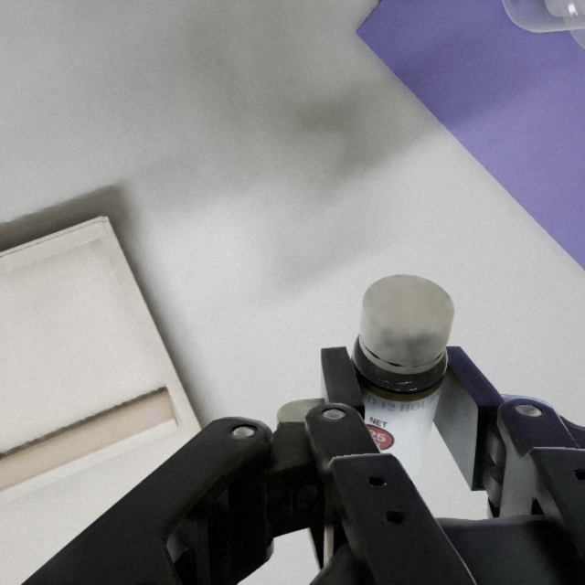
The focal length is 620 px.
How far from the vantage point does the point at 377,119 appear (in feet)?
0.921

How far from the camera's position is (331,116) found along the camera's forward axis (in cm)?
27.5

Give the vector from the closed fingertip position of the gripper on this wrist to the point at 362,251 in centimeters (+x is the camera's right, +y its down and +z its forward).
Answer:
(0.7, -4.3, 12.4)

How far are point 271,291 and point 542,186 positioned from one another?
144mm

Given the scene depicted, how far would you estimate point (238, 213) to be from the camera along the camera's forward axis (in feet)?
0.906

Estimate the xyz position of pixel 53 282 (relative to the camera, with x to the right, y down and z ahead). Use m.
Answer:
(-0.101, -0.004, 0.263)

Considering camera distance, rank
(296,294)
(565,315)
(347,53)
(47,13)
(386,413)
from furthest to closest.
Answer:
(565,315) > (296,294) > (347,53) > (47,13) > (386,413)

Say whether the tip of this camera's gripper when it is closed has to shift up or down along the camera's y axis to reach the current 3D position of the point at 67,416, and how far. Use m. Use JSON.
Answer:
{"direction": "down", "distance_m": 0.031}

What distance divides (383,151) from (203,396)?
142 mm

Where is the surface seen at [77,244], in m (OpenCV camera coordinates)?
(-0.081, -0.018, 0.235)

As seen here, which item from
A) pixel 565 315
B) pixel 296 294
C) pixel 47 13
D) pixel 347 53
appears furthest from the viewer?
pixel 565 315

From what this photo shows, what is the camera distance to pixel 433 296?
14.6 centimetres

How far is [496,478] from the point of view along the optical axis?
0.131 m

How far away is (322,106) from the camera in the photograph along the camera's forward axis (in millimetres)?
273

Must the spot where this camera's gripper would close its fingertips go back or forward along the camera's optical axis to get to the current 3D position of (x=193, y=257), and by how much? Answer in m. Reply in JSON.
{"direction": "forward", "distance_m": 0.104}

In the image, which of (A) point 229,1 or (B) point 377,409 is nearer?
(B) point 377,409

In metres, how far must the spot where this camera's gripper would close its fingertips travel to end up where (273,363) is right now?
0.133

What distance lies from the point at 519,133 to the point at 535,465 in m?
0.232

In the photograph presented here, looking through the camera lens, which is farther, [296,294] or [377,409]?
[296,294]

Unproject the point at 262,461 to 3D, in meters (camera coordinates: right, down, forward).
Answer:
(-0.006, 0.032, 0.117)

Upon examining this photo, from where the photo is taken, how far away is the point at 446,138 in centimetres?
29.2

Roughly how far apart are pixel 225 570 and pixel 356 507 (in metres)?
0.039

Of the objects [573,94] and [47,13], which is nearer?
[47,13]

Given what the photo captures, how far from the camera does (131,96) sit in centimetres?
25.2

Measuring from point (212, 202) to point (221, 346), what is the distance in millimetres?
67

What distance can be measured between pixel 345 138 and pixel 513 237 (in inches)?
4.07

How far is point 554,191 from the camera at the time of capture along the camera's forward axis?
0.311 meters
